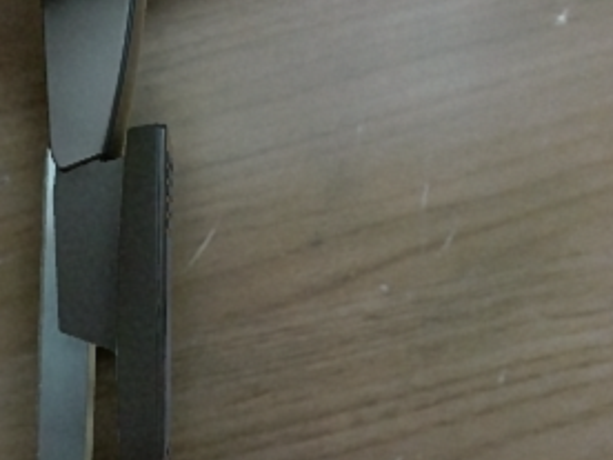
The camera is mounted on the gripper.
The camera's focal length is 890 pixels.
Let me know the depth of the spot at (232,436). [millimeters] ~266 millimeters
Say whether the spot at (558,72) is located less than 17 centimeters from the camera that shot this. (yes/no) no
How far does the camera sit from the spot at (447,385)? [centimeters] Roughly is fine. ~27 centimeters
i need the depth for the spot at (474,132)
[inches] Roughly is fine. ~11 inches
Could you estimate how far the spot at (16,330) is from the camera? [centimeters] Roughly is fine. ~26 centimeters
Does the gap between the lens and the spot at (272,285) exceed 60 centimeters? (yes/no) no
